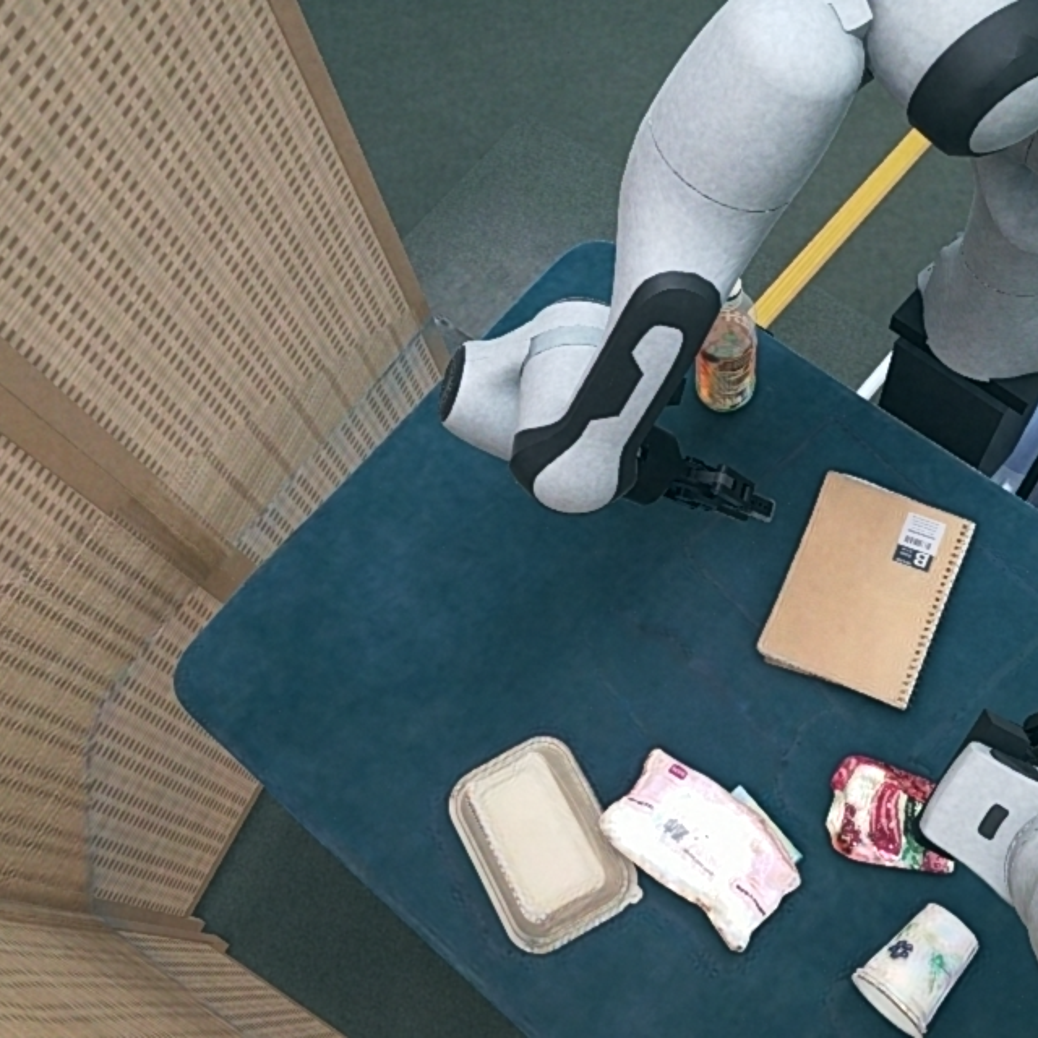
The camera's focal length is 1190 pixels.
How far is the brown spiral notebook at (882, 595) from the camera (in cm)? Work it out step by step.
Actual span ≈ 15.4 cm
Opposite edges: (792, 562), (942, 618)
Span in the image = √((942 − 792)² + (618 − 562)²) = 160 px
Distance = focal length × actual span ÷ span in the image = 1190 × 15.4 ÷ 160 = 114.5 cm
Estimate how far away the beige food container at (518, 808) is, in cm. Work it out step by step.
Actual span ≈ 18.6 cm
Opposite edges: (493, 759), (588, 930)
Span in the image = √((588 − 493)² + (930 − 759)²) = 196 px
Distance = focal length × actual span ÷ span in the image = 1190 × 18.6 ÷ 196 = 112.9 cm
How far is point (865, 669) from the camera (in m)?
1.151
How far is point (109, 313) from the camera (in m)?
1.161
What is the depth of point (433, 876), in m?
1.152
